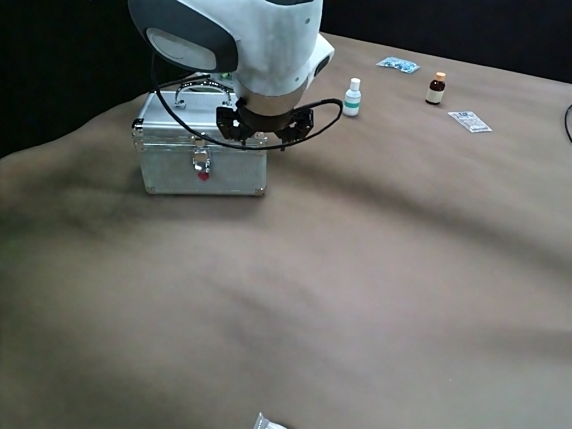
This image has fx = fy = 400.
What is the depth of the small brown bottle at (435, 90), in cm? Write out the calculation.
Real span ≈ 7.1 cm
Edge pixels: (431, 104), (438, 81)
Span in pixels = √((438 - 431)² + (104 - 81)²) = 24 px
Depth = focal length · real span / span in pixels = 400 · 7.1 / 24 = 118.3 cm
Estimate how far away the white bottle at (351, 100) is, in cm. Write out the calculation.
Real span ≈ 7.0 cm
Edge pixels: (349, 115), (353, 90)
Span in pixels = √((353 - 349)² + (115 - 90)²) = 25 px
Depth = focal length · real span / span in pixels = 400 · 7.0 / 25 = 112.0 cm
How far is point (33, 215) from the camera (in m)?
0.751
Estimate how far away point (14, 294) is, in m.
0.614
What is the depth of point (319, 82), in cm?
130.7
